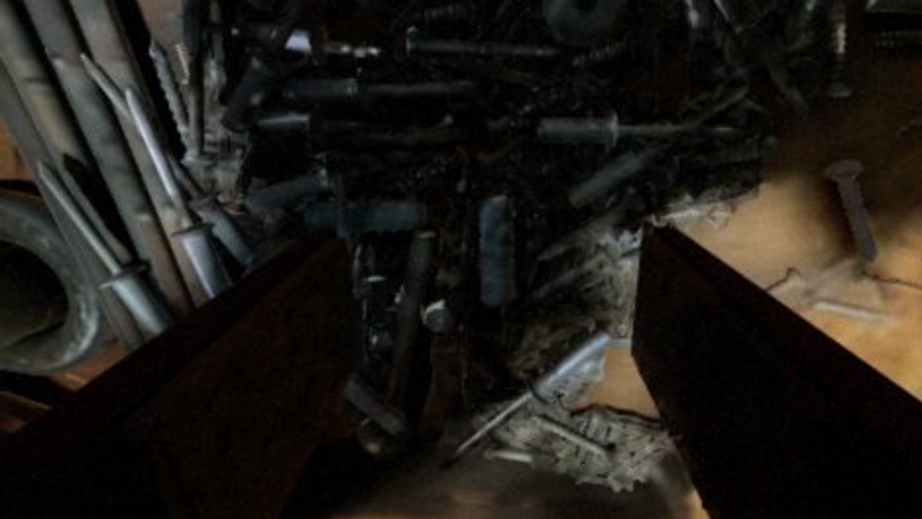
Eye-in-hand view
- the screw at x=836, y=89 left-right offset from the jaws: 8 centimetres to the right
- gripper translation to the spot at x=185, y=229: 7 centimetres to the left; 0 centimetres up; 2 centimetres forward
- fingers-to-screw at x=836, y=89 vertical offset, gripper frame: 3 centimetres up
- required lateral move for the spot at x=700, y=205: Right
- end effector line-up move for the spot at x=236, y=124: 5 centimetres to the left; 3 centimetres up
